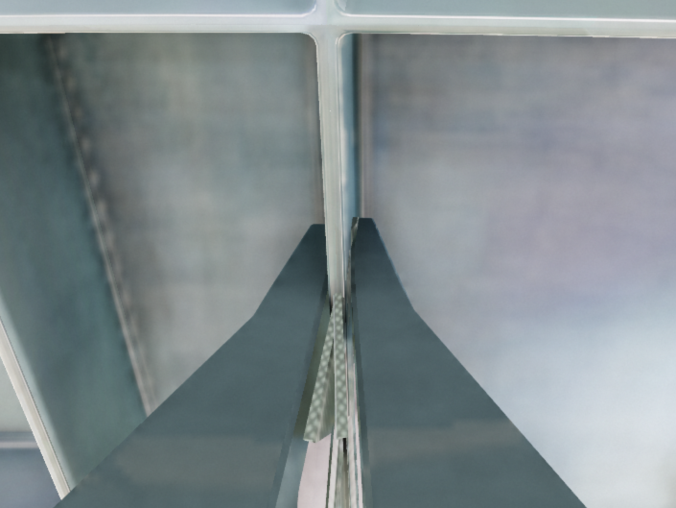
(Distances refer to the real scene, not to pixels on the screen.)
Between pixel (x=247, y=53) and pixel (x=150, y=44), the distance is 1.4 cm.
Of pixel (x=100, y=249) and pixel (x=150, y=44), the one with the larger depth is pixel (x=100, y=249).
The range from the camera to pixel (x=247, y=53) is 12.8 cm.
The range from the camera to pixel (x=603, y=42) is 12.3 cm.
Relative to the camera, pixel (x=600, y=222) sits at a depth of 14.5 cm.
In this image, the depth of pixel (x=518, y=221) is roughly 14.6 cm.
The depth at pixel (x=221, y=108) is 13.5 cm.
